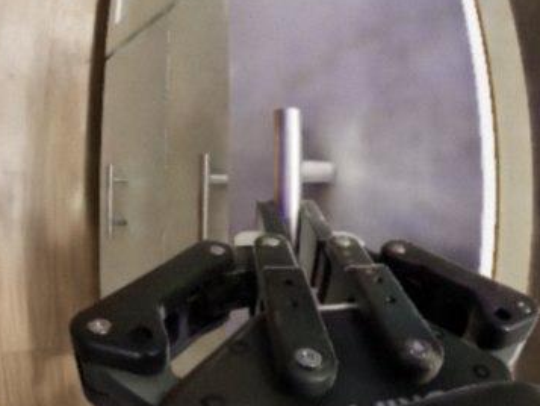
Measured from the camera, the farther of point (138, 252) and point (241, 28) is point (138, 252).
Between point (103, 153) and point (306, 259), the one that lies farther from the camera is point (103, 153).
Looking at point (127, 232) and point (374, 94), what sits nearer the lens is point (374, 94).
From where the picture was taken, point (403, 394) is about 72 millimetres away.
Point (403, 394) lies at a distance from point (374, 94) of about 129 millimetres.
